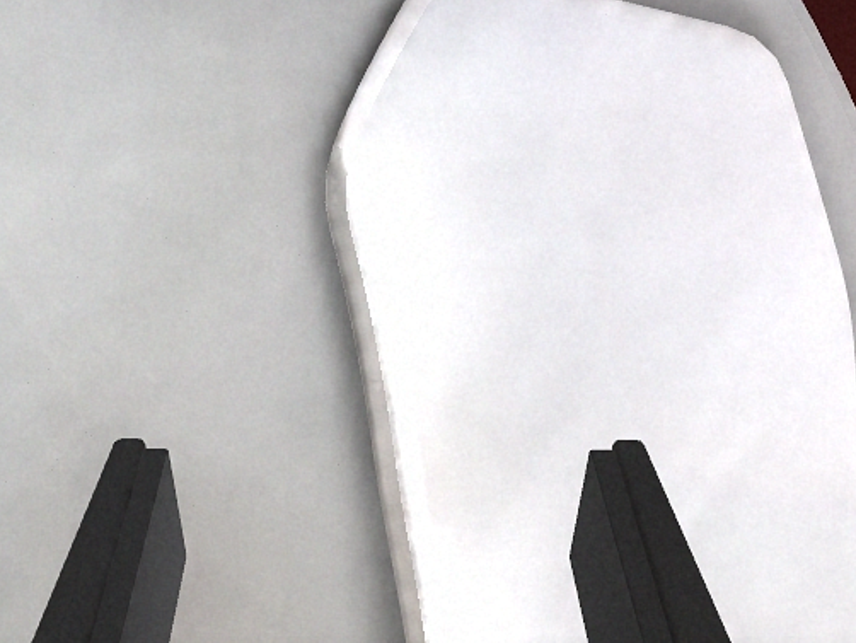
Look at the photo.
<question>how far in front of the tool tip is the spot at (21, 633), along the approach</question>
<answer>69 mm</answer>
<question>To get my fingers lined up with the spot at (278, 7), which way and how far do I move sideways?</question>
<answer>left: 25 mm</answer>
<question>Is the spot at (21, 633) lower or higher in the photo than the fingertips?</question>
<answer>lower</answer>
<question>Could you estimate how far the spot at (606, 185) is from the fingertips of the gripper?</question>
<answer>140 mm</answer>
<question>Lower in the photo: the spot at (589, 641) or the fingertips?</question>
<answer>the spot at (589, 641)</answer>
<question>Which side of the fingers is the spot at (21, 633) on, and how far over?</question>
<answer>left: 100 mm</answer>
